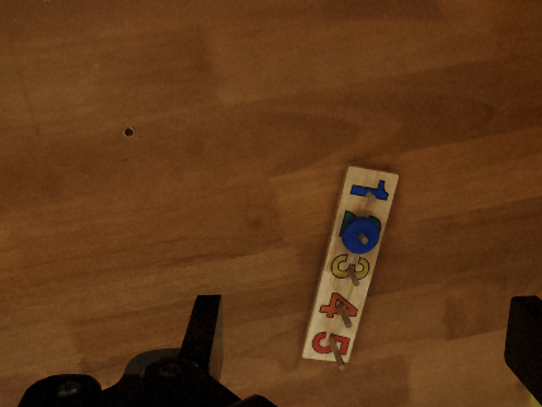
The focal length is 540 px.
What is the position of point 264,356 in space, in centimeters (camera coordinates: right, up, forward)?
(-0.7, -16.7, 58.9)

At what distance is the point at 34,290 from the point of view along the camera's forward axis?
1.750 feet

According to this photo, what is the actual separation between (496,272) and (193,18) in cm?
41.9

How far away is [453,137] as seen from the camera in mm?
545

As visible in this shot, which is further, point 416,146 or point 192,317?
point 416,146

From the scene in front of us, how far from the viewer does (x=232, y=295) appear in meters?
0.563

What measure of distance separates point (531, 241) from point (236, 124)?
1.148 ft

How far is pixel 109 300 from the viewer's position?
1.794ft

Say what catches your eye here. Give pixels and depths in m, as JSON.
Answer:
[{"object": "blue disk", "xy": [350, 235], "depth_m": 0.537}]

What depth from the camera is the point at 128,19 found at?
47.4 cm

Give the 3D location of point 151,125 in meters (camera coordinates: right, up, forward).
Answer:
(-0.111, 0.073, 0.502)

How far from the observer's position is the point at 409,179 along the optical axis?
552mm

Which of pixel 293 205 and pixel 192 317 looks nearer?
pixel 192 317

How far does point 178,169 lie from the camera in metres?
0.517

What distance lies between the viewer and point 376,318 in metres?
0.594

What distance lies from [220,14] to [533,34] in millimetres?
306

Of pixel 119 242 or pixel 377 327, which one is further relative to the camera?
pixel 377 327

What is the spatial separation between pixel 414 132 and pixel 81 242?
0.345m
